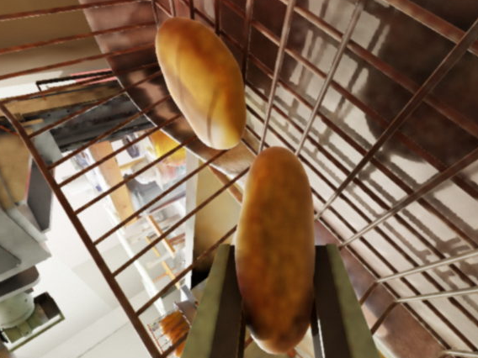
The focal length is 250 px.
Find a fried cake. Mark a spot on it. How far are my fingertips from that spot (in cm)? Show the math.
Where the fingertips would meet: pixel (278, 265), depth ≈ 11.2 cm
Fried cake: pixel (285, 285), depth ≈ 8.0 cm
Ahead = object depth - fingertip depth = 8.0 - 11.2 = -3.2 cm
Right of the fingertips ≈ 0.2 cm
Down from the fingertips ≈ -0.3 cm
Distance = √(ahead² + right² + down²) = √((-3.2)² + 0.2² + (-0.3)²) = 3.2 cm
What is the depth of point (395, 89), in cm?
11.7
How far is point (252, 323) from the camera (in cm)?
8.6
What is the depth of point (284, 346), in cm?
9.3
